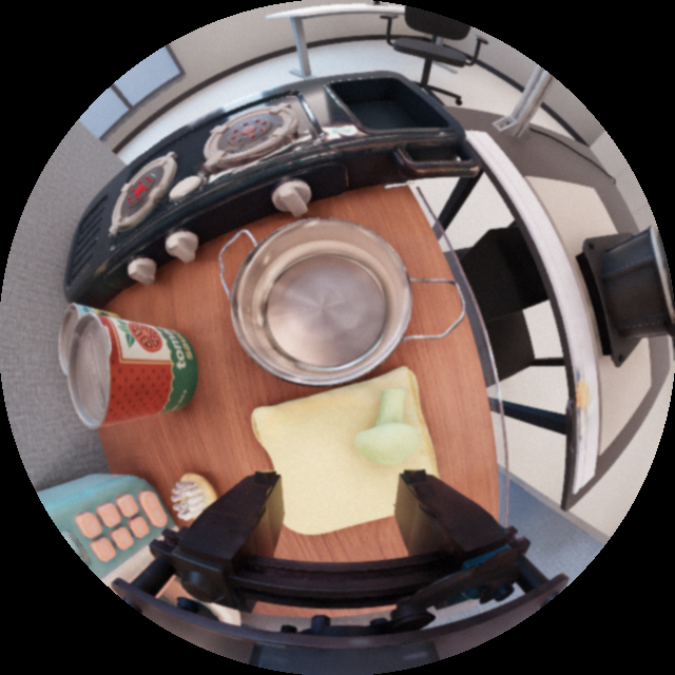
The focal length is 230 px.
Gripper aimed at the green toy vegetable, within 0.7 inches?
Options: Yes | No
No
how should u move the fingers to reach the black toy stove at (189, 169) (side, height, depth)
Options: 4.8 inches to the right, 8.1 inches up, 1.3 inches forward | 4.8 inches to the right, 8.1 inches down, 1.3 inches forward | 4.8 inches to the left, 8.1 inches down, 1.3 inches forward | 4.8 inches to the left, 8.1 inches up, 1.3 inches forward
4.8 inches to the left, 8.1 inches up, 1.3 inches forward
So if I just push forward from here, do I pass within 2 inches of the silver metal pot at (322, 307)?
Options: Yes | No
No
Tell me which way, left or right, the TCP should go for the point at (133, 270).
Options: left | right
left
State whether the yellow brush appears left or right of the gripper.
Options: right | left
left
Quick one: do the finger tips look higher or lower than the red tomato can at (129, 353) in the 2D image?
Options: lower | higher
lower
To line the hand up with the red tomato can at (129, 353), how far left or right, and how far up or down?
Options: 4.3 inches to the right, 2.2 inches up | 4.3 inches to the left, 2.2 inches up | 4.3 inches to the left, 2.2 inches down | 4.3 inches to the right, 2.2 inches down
4.3 inches to the left, 2.2 inches up
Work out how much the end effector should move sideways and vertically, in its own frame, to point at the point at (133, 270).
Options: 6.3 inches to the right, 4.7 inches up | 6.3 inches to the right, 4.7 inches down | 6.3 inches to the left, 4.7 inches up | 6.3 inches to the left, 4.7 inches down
6.3 inches to the left, 4.7 inches up
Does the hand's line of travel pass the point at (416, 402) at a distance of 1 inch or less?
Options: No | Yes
No
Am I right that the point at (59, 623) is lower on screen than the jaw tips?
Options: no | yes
yes
